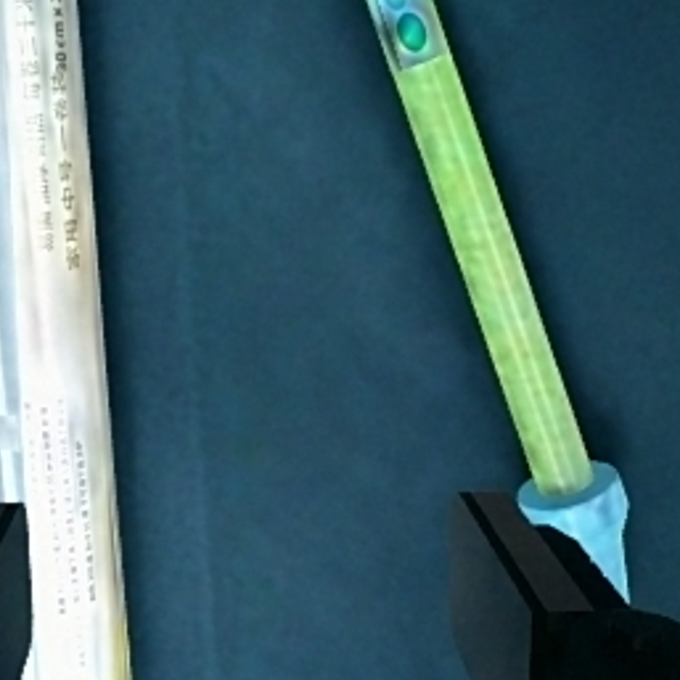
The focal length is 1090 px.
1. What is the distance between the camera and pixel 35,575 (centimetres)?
31.7 cm
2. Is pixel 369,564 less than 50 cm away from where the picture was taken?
Yes
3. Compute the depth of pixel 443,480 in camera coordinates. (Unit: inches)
14.2 in
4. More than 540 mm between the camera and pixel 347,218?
No
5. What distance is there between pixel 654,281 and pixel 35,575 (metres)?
0.209 m
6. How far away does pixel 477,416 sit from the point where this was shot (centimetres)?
35.6 cm
